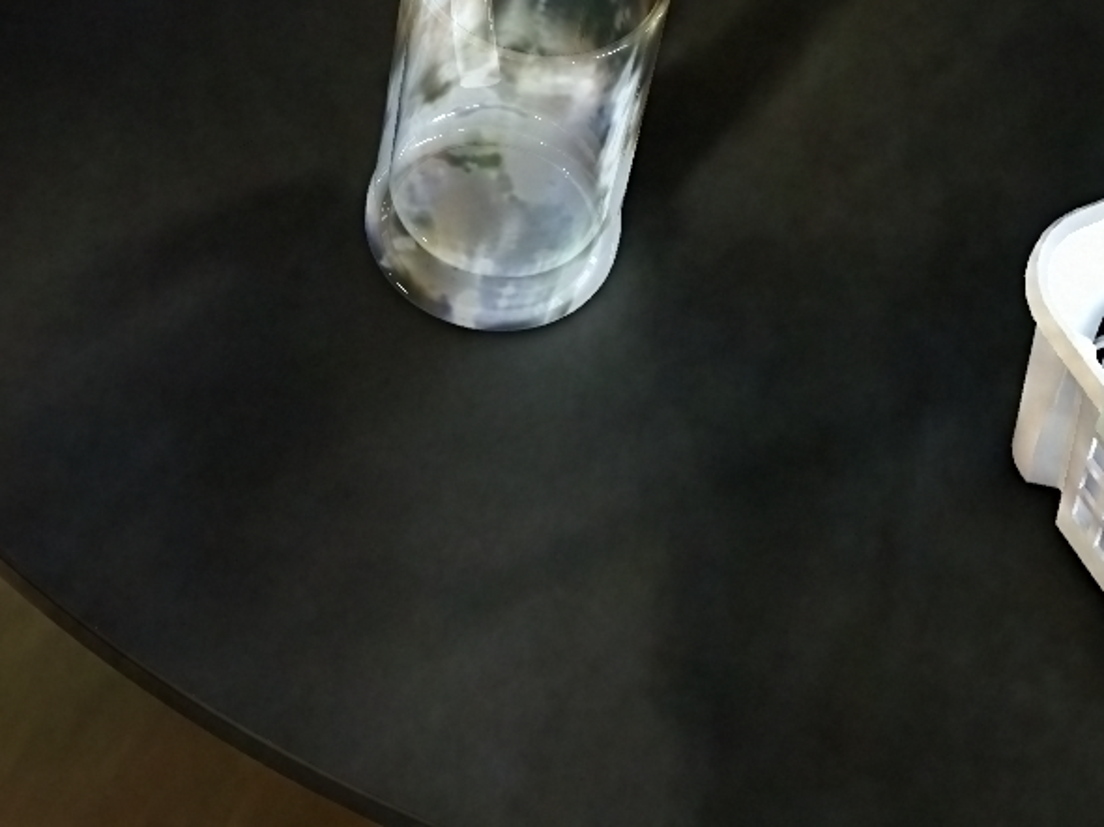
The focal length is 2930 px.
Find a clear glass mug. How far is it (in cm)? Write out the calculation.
Location: (522, 161)
Edges: (391, 65), (641, 119)
Apparent size = √((641 − 391)² + (119 − 65)²) = 256 px
True size ≈ 8.9 cm
Distance from the camera = focal length × true size / apparent size = 2930 × 8.9 / 256 = 101.9 cm
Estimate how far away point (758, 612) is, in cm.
103.4
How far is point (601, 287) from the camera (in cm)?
111.0
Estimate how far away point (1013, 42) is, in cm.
119.8
